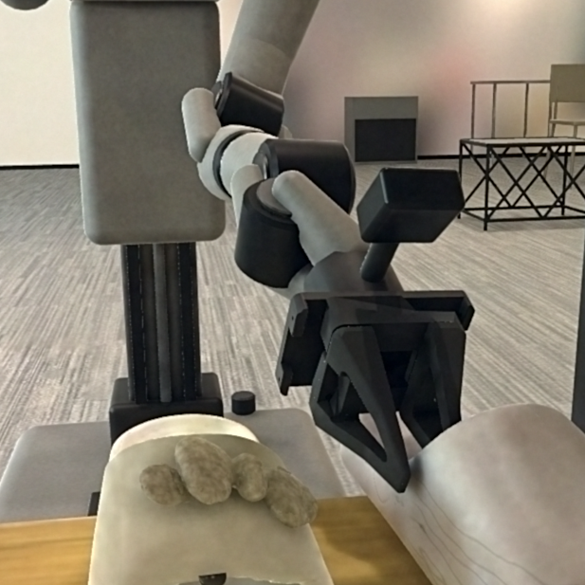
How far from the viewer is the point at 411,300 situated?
1.476ft

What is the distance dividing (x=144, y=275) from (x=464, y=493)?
2.742ft

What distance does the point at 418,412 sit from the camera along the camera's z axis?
0.453 meters

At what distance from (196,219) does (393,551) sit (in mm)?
645

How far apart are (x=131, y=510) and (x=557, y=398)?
174.8 cm

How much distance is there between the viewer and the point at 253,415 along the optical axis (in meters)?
1.342

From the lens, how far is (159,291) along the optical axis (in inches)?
44.51

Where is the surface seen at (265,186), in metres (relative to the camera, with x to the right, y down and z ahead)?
(-0.016, -0.066, 0.517)

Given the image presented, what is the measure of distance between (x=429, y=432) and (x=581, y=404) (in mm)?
119

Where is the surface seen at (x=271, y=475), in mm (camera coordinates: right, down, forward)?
(-9, 75, 346)

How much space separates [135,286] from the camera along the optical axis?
44.25 inches

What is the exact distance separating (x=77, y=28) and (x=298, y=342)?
2.063ft

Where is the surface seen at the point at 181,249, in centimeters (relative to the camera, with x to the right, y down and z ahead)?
(-14.8, -5.7, 112.2)

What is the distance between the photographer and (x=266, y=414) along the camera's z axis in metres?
1.345

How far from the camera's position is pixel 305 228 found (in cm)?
49.3

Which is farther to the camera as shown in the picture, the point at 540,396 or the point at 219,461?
the point at 540,396

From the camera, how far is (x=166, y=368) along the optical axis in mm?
1157

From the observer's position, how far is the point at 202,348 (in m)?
2.347

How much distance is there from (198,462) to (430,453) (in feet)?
0.375
